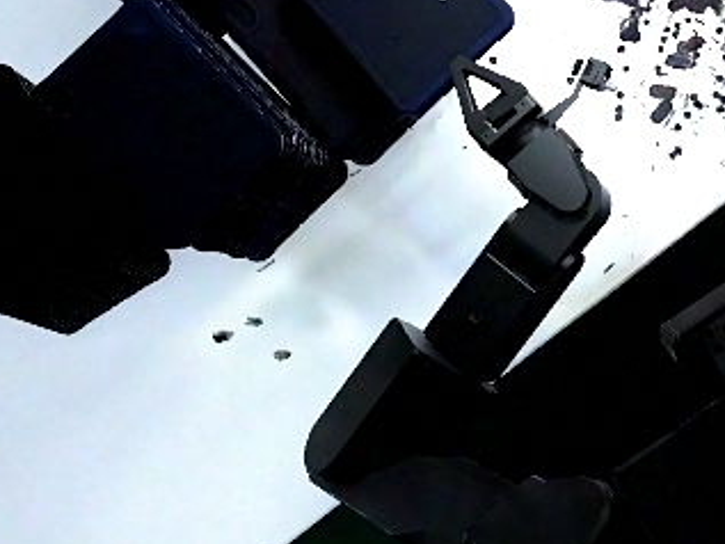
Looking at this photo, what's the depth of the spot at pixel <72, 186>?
1.64 meters.
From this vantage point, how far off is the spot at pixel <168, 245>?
1.55 meters.
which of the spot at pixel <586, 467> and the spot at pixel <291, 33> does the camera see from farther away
The spot at pixel <586, 467>.
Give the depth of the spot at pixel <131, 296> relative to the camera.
1.89 meters.
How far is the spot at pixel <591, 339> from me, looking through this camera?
2.55 meters.
